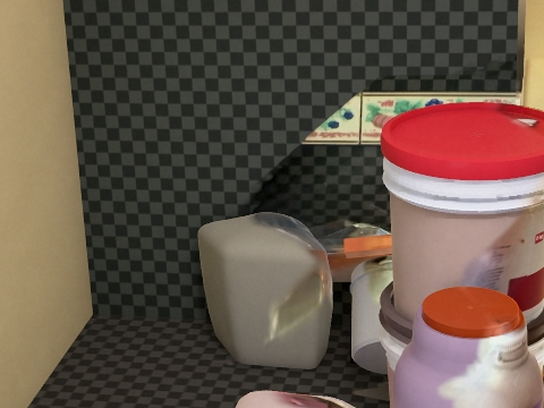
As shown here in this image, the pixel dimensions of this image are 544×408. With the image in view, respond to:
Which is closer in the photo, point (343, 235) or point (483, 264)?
point (483, 264)

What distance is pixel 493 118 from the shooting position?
144.0 cm

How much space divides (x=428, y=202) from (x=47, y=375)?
662 millimetres

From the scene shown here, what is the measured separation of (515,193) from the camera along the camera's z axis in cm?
130.2

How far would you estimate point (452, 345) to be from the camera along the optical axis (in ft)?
4.038

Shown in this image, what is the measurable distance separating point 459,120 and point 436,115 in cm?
3.4

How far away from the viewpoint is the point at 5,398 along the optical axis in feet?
5.187

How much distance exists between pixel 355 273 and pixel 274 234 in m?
0.123

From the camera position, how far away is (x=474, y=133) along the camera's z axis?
1.392 meters

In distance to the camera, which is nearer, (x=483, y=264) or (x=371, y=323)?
(x=483, y=264)

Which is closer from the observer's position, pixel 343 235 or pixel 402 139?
pixel 402 139

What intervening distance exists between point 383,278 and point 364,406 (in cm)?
16.7

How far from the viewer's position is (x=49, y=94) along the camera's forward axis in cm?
170.4

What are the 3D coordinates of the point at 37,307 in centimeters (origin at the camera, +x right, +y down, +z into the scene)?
(-31.2, 13.8, 168.5)

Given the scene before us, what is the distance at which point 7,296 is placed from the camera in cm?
157.9

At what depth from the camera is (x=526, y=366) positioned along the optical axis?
1264 mm

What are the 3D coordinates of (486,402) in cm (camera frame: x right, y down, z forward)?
(20.8, 19.3, 123.0)

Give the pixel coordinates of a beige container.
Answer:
(253,261)
